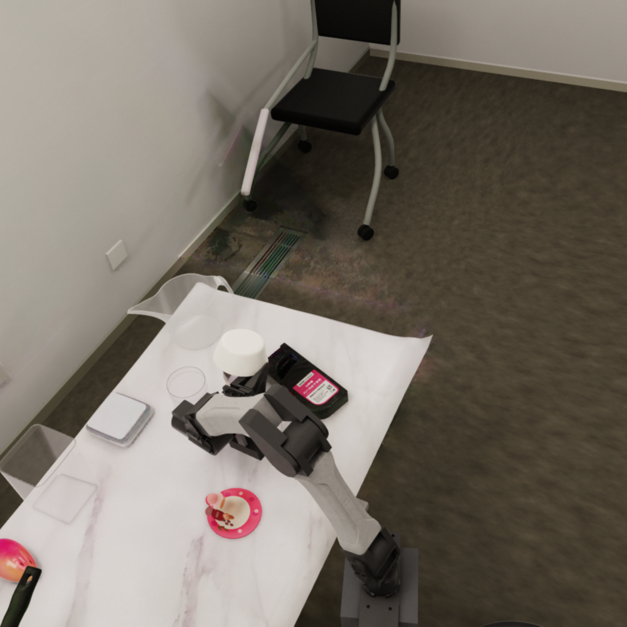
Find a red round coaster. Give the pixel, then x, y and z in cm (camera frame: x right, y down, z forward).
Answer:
[237,522], at (-15.5, 42.6, 134.7)

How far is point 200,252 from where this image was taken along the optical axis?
3077 mm

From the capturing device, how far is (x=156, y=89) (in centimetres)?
254.2

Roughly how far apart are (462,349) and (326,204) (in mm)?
1093

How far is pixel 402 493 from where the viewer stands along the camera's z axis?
215.2cm

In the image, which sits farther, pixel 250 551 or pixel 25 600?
pixel 250 551

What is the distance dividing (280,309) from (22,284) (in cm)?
98.8

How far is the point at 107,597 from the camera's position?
1.26m

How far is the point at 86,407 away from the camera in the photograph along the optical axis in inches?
98.28

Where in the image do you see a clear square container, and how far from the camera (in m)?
(47,453), 1.413 m

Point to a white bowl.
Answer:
(233, 357)

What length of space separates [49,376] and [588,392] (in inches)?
76.99

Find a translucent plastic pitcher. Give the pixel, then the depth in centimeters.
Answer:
[193,312], 176.4 centimeters

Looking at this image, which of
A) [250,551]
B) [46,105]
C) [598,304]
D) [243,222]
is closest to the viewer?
[250,551]

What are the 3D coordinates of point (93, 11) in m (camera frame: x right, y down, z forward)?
(-0.717, -0.983, 2.158)

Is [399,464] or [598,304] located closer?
[399,464]

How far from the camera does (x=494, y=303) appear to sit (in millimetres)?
2707

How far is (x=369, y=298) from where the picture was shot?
2.78 m

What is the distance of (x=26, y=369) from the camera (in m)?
2.33

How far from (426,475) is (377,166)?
1431mm

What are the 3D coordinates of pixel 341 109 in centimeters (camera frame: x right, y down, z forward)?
(12.4, -91.4, 296.8)
